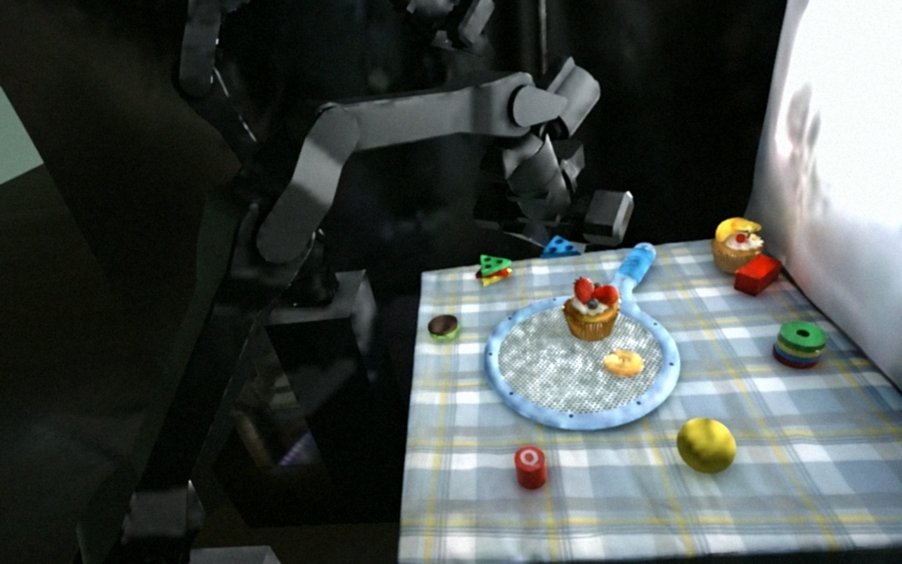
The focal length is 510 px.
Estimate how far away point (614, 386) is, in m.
0.581
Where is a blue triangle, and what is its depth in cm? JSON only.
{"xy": [552, 248], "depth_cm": 67.8}
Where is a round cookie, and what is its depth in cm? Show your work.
Location: (633, 365)
Opposite edges: (603, 359), (643, 367)
Size in pixels = √((643 - 603)² + (367 - 359)²) = 41 px
True size ≈ 4.5 cm
Distance = focal length × true size / size in pixels = 510 × 4.5 / 41 = 56.0 cm
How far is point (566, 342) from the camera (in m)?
0.641
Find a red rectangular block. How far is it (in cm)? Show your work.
Location: (768, 267)
Opposite edges: (738, 290), (776, 260)
Size in pixels = √((776 - 738)² + (290 - 260)²) = 48 px
True size ≈ 6.6 cm
Distance = focal length × true size / size in pixels = 510 × 6.6 / 48 = 70.1 cm
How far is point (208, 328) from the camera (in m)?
0.351
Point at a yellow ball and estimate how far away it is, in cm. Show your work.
Location: (704, 441)
Opposite edges: (687, 465), (724, 427)
Size in pixels = √((724 - 687)² + (465 - 427)²) = 53 px
True size ≈ 4.9 cm
Distance = focal length × true size / size in pixels = 510 × 4.9 / 53 = 47.2 cm
